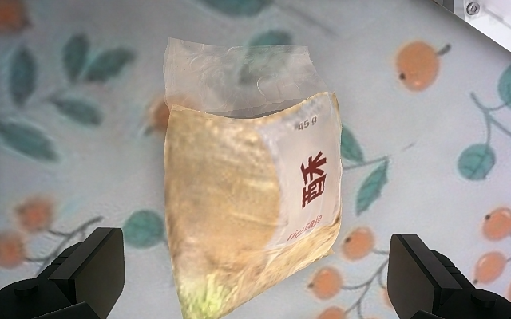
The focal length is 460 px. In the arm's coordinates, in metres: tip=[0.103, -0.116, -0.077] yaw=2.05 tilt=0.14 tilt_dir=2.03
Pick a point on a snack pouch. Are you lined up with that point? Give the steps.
Snack pouch: at (241, 170)
Going straight down, the gripper lands at: (249, 227)
Error right in the image ≈ -0.004 m
Error up in the image ≈ 0.023 m
Image right, in the arm's axes = (cos(yaw), sin(yaw)) = (cos(2.05), sin(2.05)) = (-0.461, 0.887)
Image up, in the arm's axes = (-sin(yaw), cos(yaw)) = (-0.887, -0.461)
Move = error right · image right + error up · image up = -0.004 · (-0.461, 0.887) + 0.023 · (-0.887, -0.461) = (-0.019, -0.014) m
New position = tip + move = (0.103, -0.116) + (-0.019, -0.014) = (0.084, -0.130) m
Length of the move = √((-0.019)² + (-0.014)²) = 0.024 m
Lined up (within 0.02 m)? 0.024 ≥ 0.02, so no
